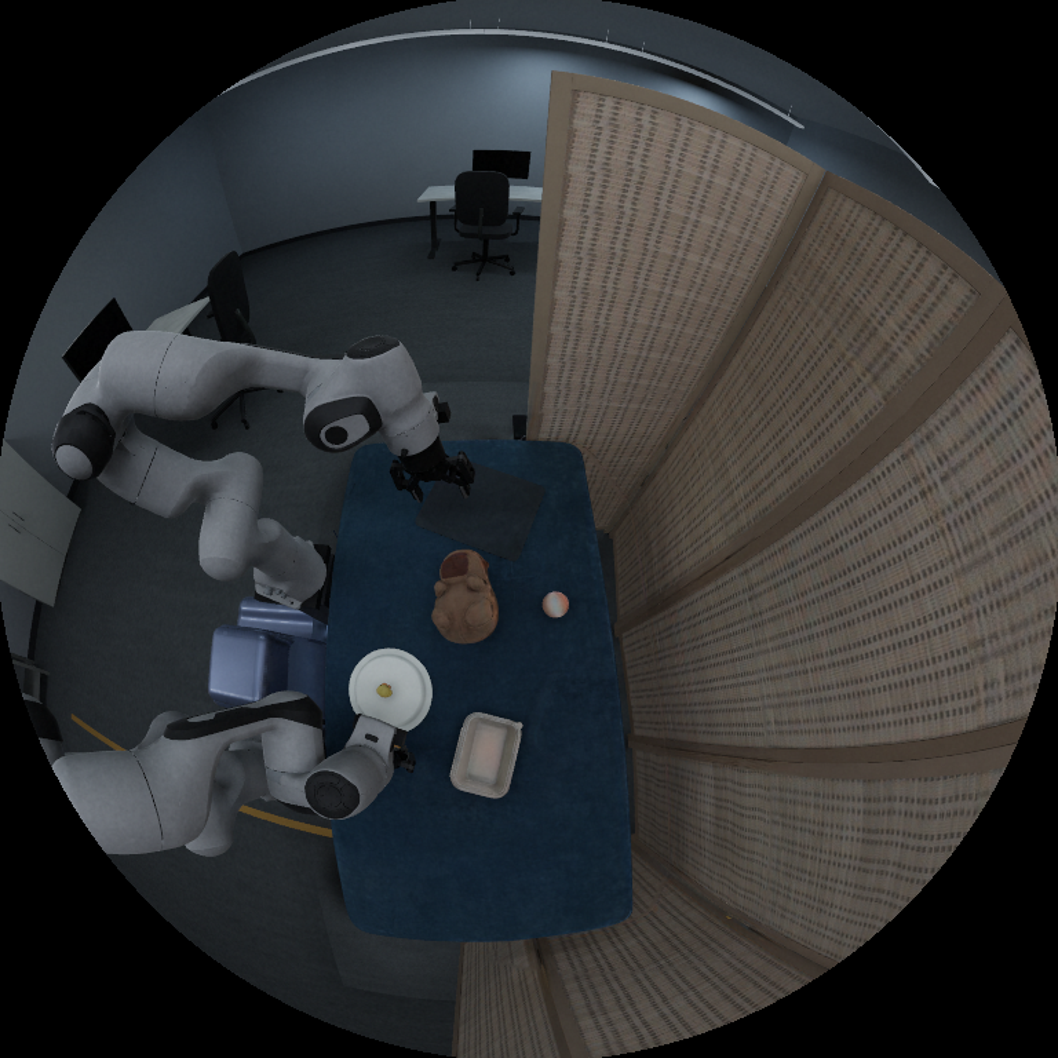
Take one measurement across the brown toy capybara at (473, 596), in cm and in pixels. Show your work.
Physical size ≈ 12.8 cm
Edge pixels: (437, 596), (495, 596)
Size in pixels = 495 − 437 = 58 px
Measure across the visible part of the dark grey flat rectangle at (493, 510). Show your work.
Physical size ≈ 29.2 cm
Edge pixels: (432, 488), (531, 525)
Size in pixels = √((531 − 432)² + (525 − 488)²) = 106 px
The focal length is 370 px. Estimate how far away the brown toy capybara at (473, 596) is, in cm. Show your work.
Distance from the camera = focal length × physical size ÷ size in pixels = 370 × 12.8 ÷ 58 = 81.7 cm
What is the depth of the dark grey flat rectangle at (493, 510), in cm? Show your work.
Distance from the camera = focal length × physical size ÷ size in pixels = 370 × 29.2 ÷ 106 = 101.9 cm
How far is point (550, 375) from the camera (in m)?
0.910
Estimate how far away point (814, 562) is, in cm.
52.3
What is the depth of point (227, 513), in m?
0.482
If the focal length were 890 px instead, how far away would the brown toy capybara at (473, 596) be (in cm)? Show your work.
Distance from the camera = focal length × physical size ÷ size in pixels = 890 × 12.8 ÷ 58 = 196.4 cm
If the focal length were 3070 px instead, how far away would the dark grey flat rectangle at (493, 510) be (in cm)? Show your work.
Distance from the camera = focal length × physical size ÷ size in pixels = 3070 × 29.2 ÷ 106 = 845.7 cm
